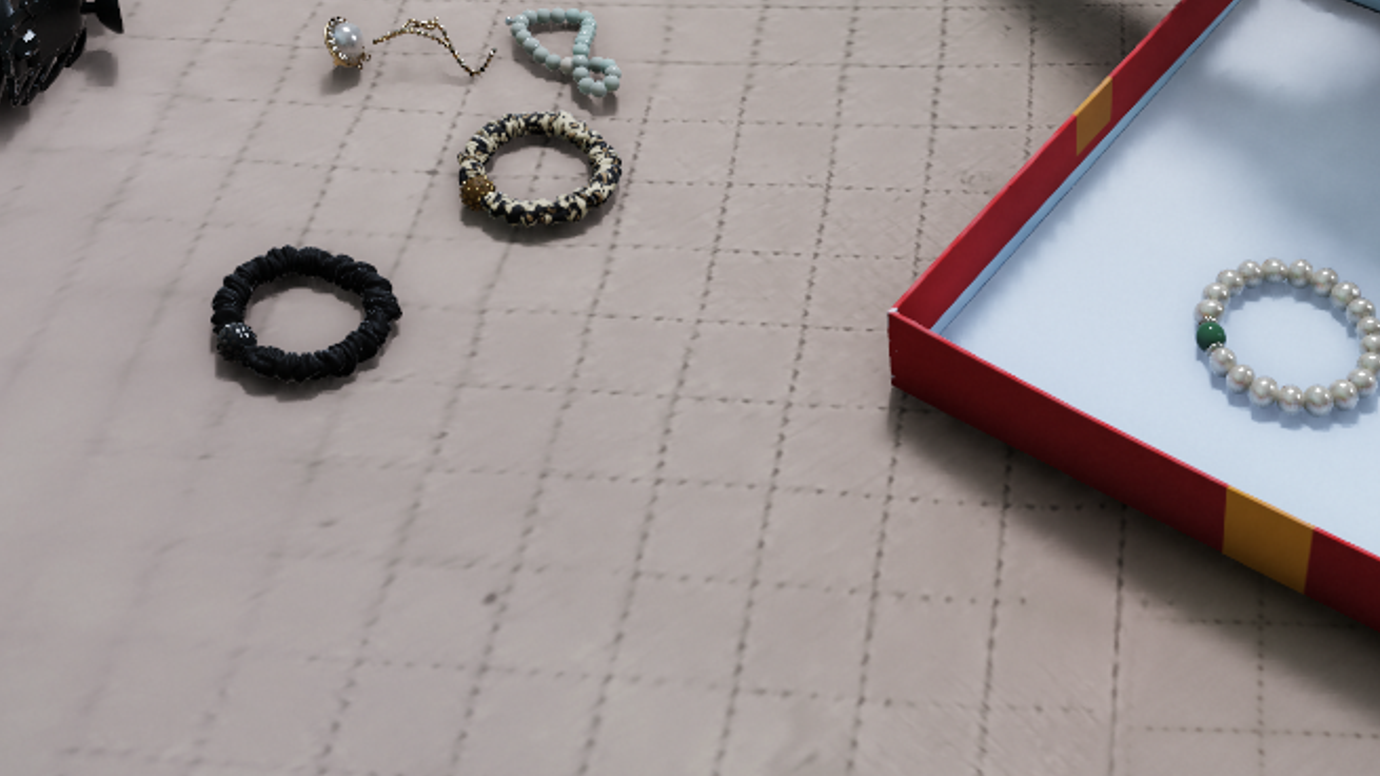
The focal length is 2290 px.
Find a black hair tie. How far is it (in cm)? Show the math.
Pixel: (283, 365)
Opposite edges: (217, 291), (385, 337)
Size in the image = sqrt((385 - 217)^2 + (337 - 291)^2) = 174 px
Physical size: about 5.6 cm
Distance = focal length * physical size / size in the image = 2290 * 5.6 / 174 = 73.7 cm
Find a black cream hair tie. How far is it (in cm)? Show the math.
Pixel: (567, 209)
Opposite edges: (459, 173), (621, 164)
Size in the image = sqrt((621 - 459)^2 + (173 - 164)^2) = 162 px
Physical size: about 5.6 cm
Distance = focal length * physical size / size in the image = 2290 * 5.6 / 162 = 79.2 cm
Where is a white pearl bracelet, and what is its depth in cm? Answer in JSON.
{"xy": [1345, 300], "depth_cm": 71.9}
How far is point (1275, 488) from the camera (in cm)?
66.8
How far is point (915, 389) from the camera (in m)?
0.704
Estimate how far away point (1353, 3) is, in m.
0.848
